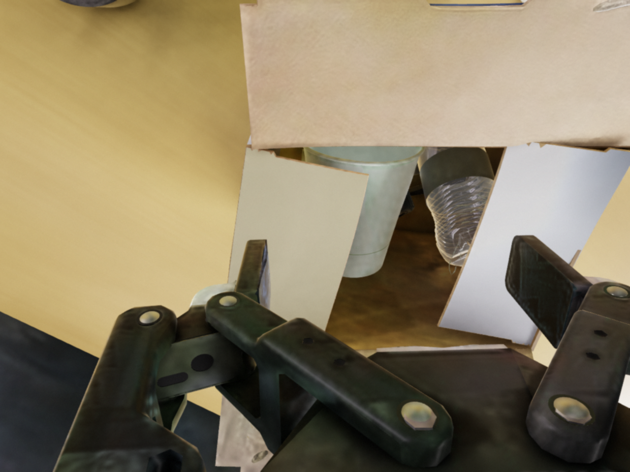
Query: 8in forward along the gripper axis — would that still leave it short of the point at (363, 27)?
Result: nope
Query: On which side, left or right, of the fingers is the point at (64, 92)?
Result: left
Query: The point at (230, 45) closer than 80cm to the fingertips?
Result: yep
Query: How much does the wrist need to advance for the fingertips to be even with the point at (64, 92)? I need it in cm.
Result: 35.1cm
